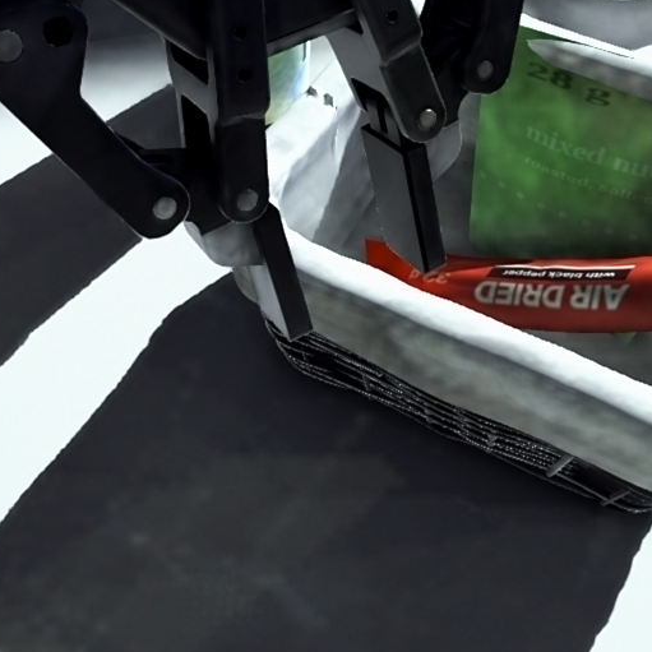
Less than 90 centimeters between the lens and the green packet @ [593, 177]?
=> yep
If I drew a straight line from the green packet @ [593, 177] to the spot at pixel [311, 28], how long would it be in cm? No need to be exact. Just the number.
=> 18
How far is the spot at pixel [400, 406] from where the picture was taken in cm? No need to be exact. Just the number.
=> 37
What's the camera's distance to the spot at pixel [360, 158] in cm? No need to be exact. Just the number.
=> 40
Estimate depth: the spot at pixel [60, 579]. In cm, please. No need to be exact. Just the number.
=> 35
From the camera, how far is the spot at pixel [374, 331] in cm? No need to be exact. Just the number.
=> 31
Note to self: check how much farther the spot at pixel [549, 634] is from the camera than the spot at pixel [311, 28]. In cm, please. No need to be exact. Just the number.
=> 12
